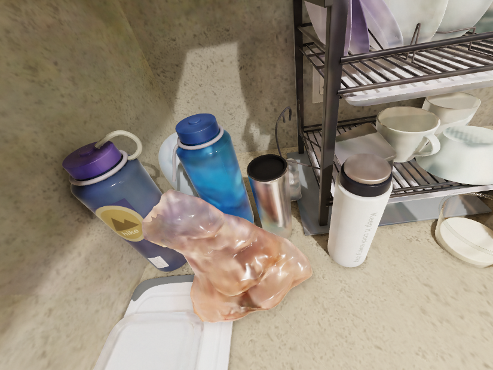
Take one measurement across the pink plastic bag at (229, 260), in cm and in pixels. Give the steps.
Real size: about 25.7 cm
Edge pixels: (168, 190), (270, 308)
Size in the image = sqrt((270 - 168)^2 + (308 - 190)^2) = 156 px
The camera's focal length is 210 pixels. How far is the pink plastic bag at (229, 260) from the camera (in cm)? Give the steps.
Distance from the camera = focal length * real size / size in the image = 210 * 25.7 / 156 = 34.6 cm
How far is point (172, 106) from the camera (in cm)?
61.3
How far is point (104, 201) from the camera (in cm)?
28.6
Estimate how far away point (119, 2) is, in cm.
45.4
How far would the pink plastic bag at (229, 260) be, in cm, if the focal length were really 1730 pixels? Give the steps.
Distance from the camera = focal length * real size / size in the image = 1730 * 25.7 / 156 = 285.0 cm
